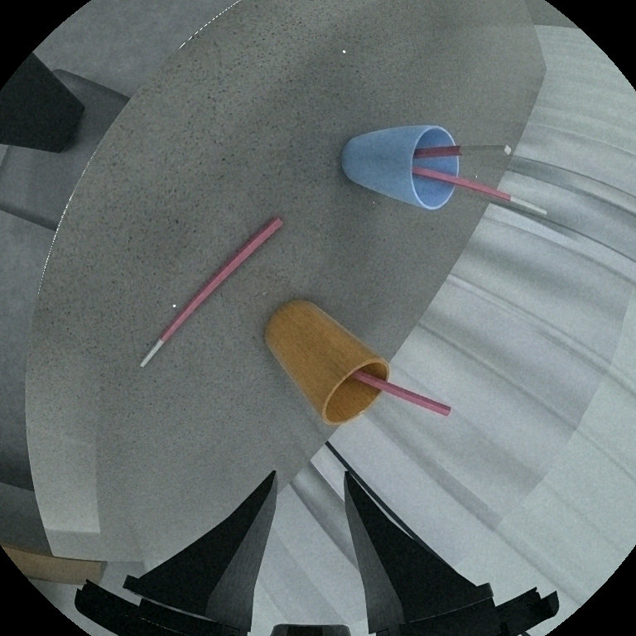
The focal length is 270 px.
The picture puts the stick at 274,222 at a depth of 0.247 meters.
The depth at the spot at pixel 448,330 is 0.510 meters.
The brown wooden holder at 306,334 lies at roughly 0.265 meters from the camera.
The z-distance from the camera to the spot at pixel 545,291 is 0.384 meters.
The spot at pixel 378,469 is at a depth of 0.484 meters.
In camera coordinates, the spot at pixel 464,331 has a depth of 0.487 meters.
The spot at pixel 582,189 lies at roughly 0.337 meters from the camera.
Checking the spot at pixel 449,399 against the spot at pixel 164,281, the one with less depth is the spot at pixel 164,281.
